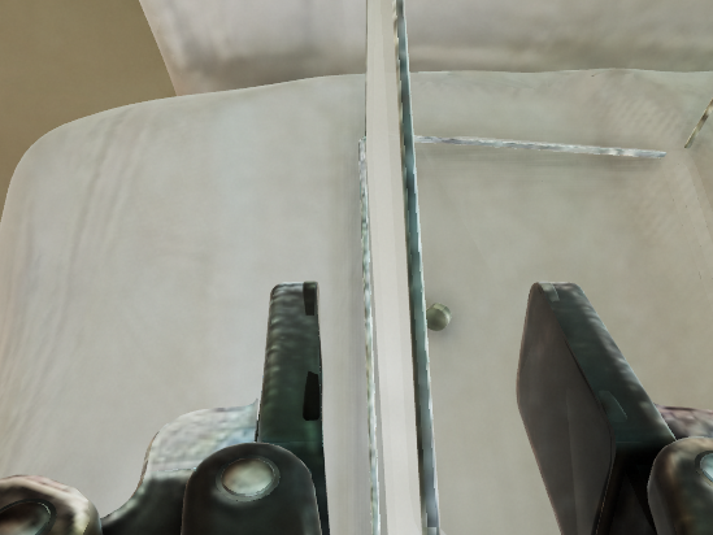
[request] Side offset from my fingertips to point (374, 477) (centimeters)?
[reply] 0.1 cm to the left, more or less.
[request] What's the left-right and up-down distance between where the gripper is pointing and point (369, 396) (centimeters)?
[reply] Shift 0.2 cm to the left and 8.6 cm down.
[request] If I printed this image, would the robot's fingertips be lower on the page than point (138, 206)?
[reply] Yes.
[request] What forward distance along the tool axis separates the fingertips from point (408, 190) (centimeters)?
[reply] Approximately 3.2 cm.
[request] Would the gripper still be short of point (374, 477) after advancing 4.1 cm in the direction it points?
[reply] yes
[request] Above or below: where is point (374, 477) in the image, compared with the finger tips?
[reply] In the image, point (374, 477) is below the finger tips.
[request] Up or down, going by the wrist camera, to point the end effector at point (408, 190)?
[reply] In the picture, up.
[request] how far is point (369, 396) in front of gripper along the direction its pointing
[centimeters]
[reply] It's 9.8 cm.
